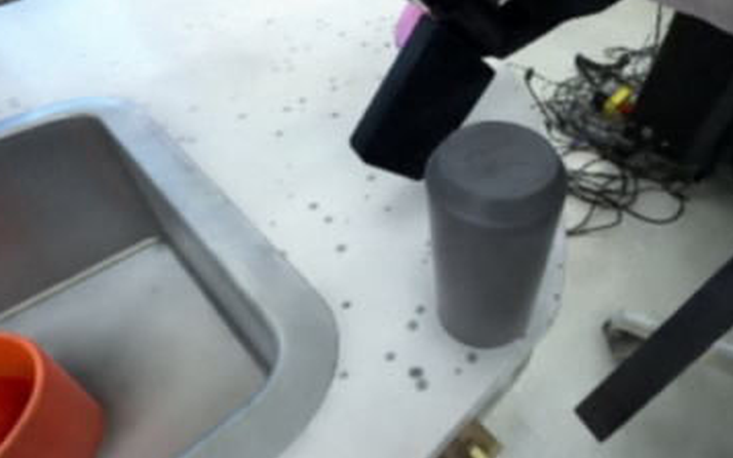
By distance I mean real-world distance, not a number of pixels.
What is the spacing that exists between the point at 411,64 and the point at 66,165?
0.584 feet

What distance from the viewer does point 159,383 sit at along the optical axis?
194 millimetres

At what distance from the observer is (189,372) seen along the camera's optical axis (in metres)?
0.194

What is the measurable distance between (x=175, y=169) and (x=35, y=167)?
0.073m

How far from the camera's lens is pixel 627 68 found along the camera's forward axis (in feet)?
3.790

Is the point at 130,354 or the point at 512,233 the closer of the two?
the point at 512,233

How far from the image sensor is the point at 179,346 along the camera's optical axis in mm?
203

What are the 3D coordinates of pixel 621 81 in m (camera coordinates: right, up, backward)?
(0.696, 0.402, -0.929)

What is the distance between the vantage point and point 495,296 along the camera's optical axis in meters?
0.081

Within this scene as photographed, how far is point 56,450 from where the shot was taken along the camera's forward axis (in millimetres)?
161

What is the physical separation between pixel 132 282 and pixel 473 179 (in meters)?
0.206

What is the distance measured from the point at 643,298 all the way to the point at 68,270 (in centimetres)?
78.4

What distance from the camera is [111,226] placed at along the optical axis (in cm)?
23.6

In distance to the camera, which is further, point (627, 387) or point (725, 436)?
point (725, 436)

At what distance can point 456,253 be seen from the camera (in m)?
0.076

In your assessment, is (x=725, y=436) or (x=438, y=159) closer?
(x=438, y=159)

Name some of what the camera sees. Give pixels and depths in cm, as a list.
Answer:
- dark gray cylinder (483,251): 7.1 cm

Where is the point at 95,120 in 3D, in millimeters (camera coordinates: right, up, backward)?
(-98, 44, -204)
